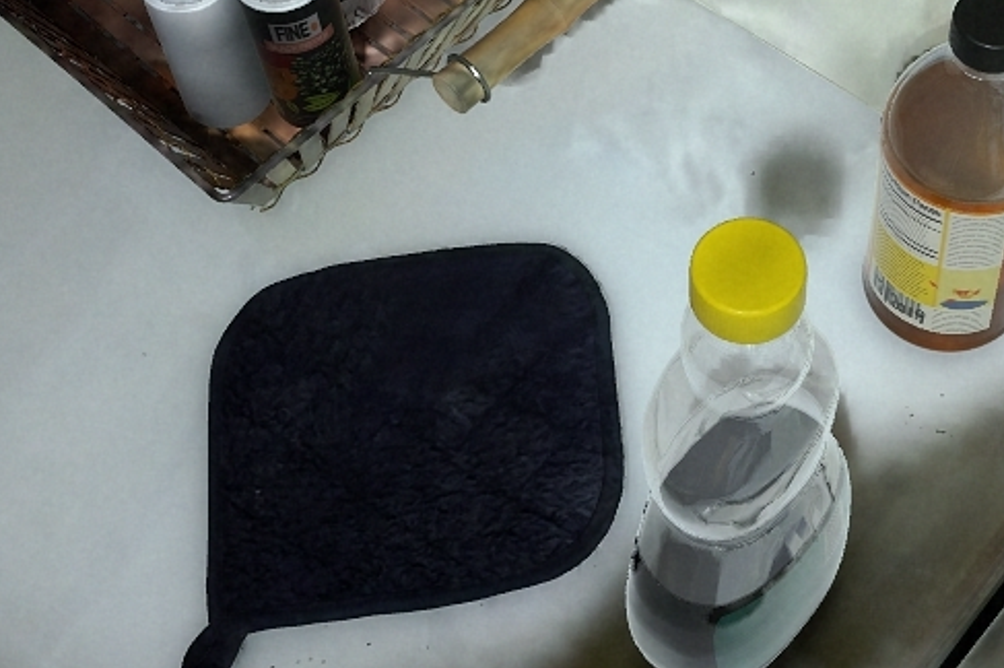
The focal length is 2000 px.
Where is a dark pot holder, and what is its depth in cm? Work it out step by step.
Location: (475, 398)
Edge pixels: (208, 480), (620, 421)
Apparent size = sqrt((620 - 208)**2 + (480 - 421)**2) = 416 px
True size ~ 16.7 cm
Depth = focal length * true size / apparent size = 2000 * 16.7 / 416 = 80.3 cm
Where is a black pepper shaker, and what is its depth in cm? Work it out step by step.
Location: (302, 7)
Edge pixels: (253, 43), (342, 11)
Apparent size = sqrt((342 - 253)**2 + (43 - 11)**2) = 95 px
True size ~ 4.0 cm
Depth = focal length * true size / apparent size = 2000 * 4.0 / 95 = 84.2 cm
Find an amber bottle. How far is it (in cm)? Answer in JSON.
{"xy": [953, 207], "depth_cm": 73.9}
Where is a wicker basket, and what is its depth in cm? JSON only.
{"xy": [149, 93], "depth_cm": 92.0}
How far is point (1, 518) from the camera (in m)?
0.808
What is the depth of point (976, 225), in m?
0.747
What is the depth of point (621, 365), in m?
0.837
